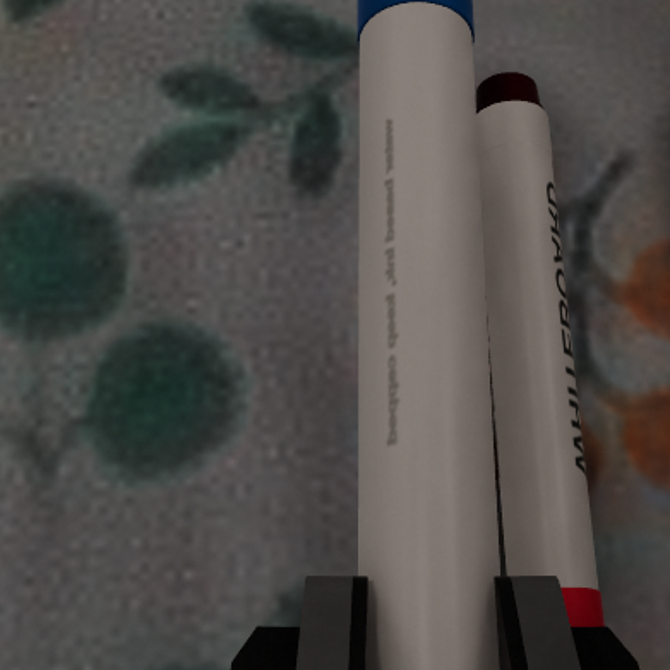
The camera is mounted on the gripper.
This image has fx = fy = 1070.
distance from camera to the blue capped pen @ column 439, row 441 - 11.6cm.
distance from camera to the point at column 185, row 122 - 23.3cm.
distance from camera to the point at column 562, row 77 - 23.6cm.
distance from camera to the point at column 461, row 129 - 13.7cm.
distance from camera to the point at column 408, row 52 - 14.0cm.
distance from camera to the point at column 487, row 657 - 10.8cm.
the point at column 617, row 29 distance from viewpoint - 24.1cm.
